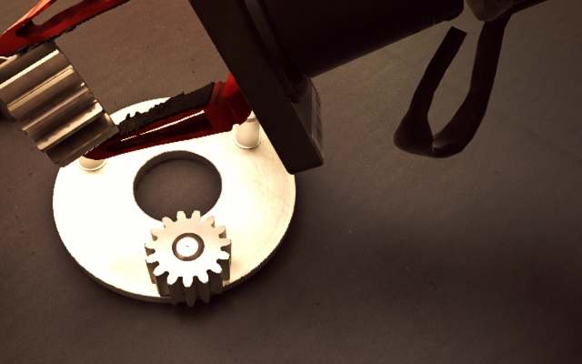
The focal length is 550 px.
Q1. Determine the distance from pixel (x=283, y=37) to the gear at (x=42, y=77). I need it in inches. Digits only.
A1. 3.4

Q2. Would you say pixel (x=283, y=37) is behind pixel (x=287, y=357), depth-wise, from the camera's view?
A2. nope

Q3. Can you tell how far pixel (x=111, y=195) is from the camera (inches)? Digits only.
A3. 12.3

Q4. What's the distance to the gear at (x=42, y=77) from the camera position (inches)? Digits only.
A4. 7.5

